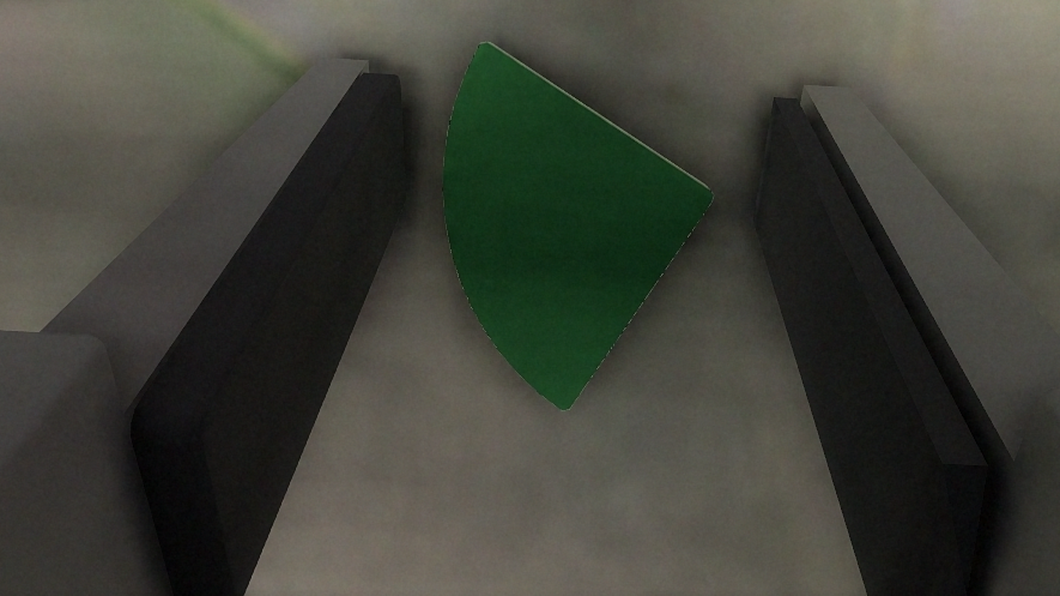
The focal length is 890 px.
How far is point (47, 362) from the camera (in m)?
0.03
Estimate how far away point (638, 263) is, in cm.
8.1
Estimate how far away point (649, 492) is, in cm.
9.1
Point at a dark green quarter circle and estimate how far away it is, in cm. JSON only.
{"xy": [552, 179], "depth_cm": 7.9}
